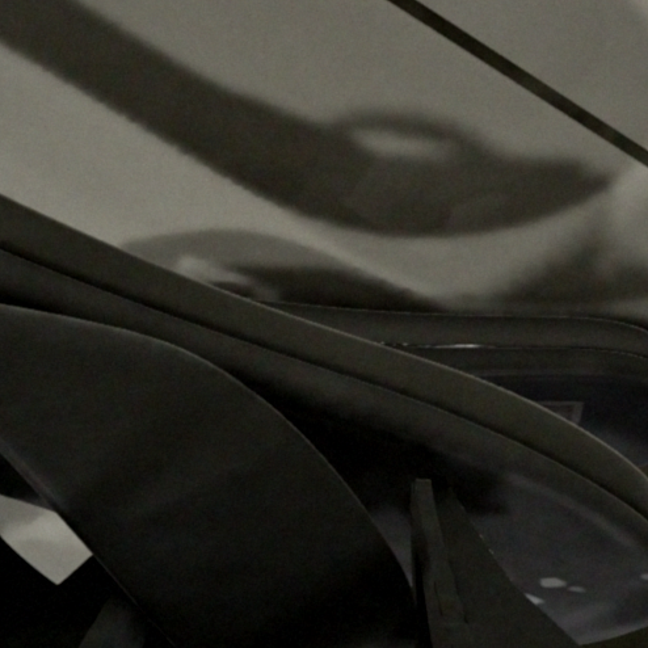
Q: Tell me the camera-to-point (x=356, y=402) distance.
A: 13.0cm.
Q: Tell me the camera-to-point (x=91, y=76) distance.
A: 20.7cm.
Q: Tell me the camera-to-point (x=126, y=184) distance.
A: 23.8cm.
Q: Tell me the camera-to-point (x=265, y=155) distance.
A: 22.1cm.
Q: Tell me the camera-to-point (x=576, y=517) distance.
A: 14.3cm.
